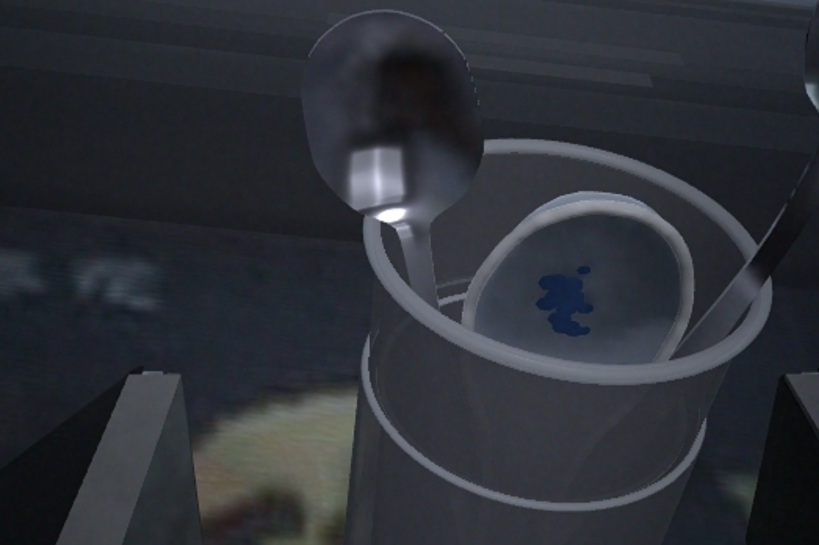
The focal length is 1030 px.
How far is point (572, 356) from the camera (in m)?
0.213
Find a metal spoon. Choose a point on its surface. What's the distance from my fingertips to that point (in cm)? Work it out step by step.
Where the fingertips would meet: pixel (474, 428), depth ≈ 13.2 cm
Metal spoon: pixel (425, 146), depth ≈ 19.4 cm
Forward = object depth − fingertip depth = 19.4 − 13.2 = 6.2 cm
Right of the fingertips ≈ -0.5 cm
Down from the fingertips ≈ -4.6 cm
Total distance = √(forward² + right² + down²) = √(6.2² + (-0.5)² + (-4.6)²) = 7.7 cm
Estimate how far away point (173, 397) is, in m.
0.114
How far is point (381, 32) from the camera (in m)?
0.178
